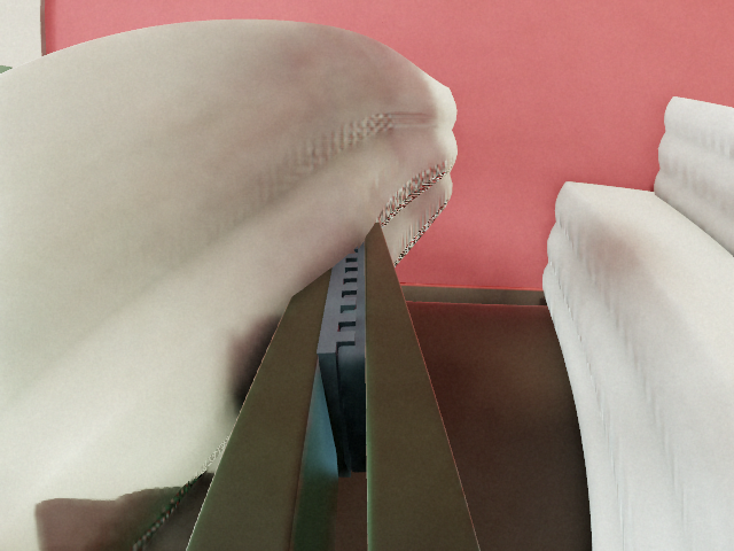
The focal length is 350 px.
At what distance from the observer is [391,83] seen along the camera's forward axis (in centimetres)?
8.8

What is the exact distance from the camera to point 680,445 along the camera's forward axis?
0.078 metres

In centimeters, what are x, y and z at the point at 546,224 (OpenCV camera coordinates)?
(17.8, -5.1, 31.7)

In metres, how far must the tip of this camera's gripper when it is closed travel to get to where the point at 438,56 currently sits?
0.266

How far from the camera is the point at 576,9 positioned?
0.694 ft

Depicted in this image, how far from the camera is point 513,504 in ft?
0.482

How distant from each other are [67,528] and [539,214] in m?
0.365

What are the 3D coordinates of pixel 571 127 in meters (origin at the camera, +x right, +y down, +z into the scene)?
(0.188, -0.135, 0.268)

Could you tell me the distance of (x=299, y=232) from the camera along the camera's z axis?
53 millimetres

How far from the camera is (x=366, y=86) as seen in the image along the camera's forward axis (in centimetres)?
7.2

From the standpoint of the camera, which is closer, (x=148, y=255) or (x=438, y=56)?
(x=148, y=255)

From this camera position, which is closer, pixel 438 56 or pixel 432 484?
pixel 432 484

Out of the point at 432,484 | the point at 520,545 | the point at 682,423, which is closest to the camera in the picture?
the point at 432,484

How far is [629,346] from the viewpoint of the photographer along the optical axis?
5.46 inches

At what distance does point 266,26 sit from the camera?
1.86 inches

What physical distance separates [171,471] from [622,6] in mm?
405

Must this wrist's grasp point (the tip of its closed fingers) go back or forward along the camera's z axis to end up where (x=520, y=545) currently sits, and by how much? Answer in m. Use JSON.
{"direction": "forward", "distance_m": 0.044}

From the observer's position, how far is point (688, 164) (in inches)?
7.26

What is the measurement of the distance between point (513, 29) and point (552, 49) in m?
0.039

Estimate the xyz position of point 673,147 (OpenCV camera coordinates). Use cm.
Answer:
(26.0, -10.8, 20.6)

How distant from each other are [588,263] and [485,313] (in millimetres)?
121

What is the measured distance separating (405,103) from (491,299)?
299mm

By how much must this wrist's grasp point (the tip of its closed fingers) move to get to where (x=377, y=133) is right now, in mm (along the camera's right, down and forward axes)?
(6, -38, 8)

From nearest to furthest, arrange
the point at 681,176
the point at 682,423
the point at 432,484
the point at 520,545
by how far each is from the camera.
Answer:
1. the point at 432,484
2. the point at 682,423
3. the point at 520,545
4. the point at 681,176

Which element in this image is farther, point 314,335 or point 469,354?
point 469,354

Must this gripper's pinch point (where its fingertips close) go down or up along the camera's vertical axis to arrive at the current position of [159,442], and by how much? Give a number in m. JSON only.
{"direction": "down", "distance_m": 0.018}

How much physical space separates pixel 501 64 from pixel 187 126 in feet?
1.009
